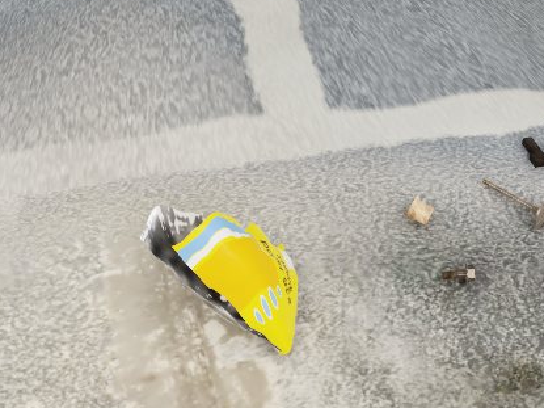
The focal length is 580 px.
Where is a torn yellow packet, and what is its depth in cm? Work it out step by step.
Position in the image: (268, 299)
Opposite edges: (153, 209), (296, 312)
Size in the image = √((296 - 153)² + (312 - 209)²) = 176 px
True size ≈ 14.4 cm
Depth = focal length × true size / size in the image = 580 × 14.4 / 176 = 47.5 cm
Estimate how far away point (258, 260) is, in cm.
44.0
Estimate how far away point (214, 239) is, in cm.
41.4
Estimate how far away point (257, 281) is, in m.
0.434
